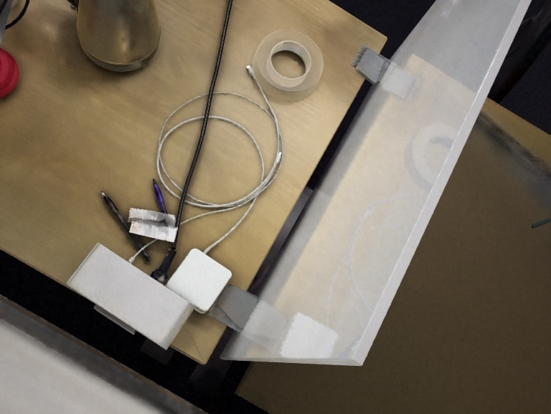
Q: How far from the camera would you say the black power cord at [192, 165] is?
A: 37.2 in
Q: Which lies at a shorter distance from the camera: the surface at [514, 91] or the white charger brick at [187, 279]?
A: the white charger brick at [187, 279]
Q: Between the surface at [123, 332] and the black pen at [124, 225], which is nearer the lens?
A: the black pen at [124, 225]
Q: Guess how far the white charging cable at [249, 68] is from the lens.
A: 40.3 in
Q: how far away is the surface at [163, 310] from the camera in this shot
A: 32.7 in
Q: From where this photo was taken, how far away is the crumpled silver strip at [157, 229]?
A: 35.1 in
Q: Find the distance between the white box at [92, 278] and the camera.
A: 32.2 in
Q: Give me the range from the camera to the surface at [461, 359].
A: 38.4 in
